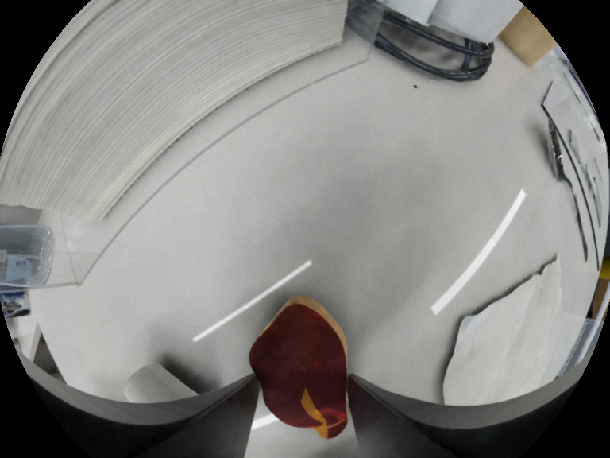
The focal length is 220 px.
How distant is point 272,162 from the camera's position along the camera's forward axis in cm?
11.7

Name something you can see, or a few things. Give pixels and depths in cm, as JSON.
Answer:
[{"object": "toy steak", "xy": [295, 365], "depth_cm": 8.7}, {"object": "crumpled white napkin", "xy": [483, 351], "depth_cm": 9.9}, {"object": "clear holder", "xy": [70, 238], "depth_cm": 11.2}]

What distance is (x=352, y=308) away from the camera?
109 millimetres

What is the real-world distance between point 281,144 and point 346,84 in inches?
2.53

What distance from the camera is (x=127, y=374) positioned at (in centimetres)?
10.4

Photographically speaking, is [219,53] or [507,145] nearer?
[219,53]

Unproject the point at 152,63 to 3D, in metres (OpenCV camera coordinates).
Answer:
(-0.069, -0.076, 0.060)

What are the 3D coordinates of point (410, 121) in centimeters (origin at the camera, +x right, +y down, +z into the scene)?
(7.0, -7.1, 11.9)

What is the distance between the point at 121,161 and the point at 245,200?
0.084m

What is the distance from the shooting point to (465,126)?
0.119 metres

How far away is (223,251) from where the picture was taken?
0.370 ft

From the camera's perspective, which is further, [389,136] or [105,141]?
[389,136]

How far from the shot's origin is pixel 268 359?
87 millimetres

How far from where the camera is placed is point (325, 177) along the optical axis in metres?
0.116

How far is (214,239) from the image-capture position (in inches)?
4.46

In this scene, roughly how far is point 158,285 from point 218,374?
6.7cm

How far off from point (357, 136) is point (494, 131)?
5.21 inches
